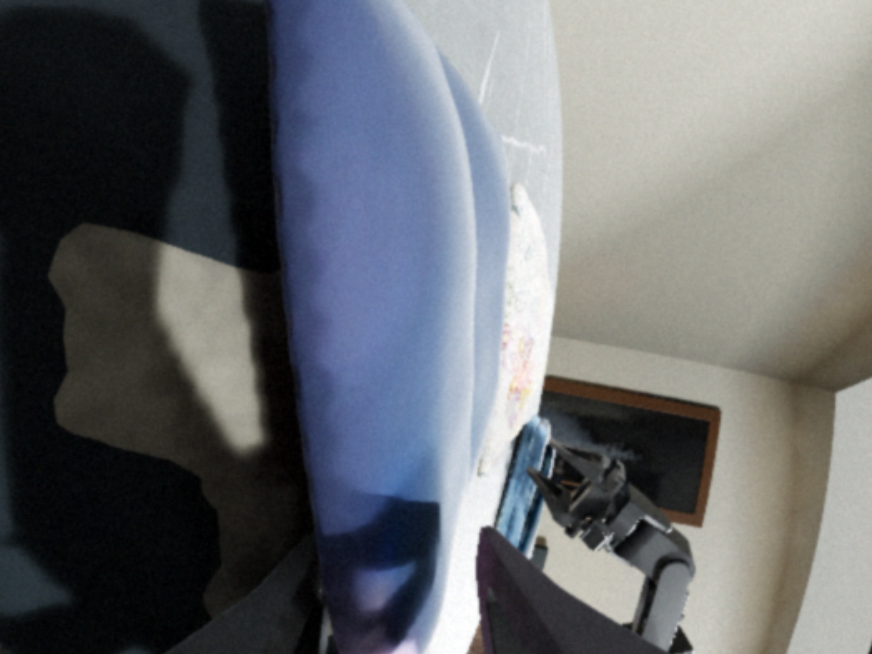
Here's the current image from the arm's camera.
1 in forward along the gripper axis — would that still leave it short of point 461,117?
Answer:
yes
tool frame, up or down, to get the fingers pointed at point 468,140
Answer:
up
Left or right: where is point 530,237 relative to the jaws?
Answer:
right
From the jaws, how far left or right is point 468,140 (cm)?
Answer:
2.0 right
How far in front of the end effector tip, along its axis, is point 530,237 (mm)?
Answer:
371
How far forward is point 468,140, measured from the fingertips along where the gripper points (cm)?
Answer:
5.5
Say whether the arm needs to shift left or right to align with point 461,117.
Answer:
right
